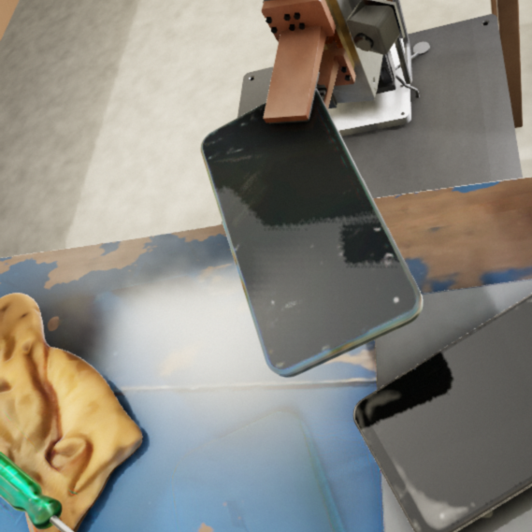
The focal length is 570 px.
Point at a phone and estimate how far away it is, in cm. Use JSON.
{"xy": [305, 280], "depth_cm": 27.9}
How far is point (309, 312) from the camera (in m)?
0.271
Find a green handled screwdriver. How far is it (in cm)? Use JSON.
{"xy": [50, 508], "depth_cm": 34.5}
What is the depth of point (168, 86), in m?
1.819
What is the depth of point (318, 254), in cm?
28.3
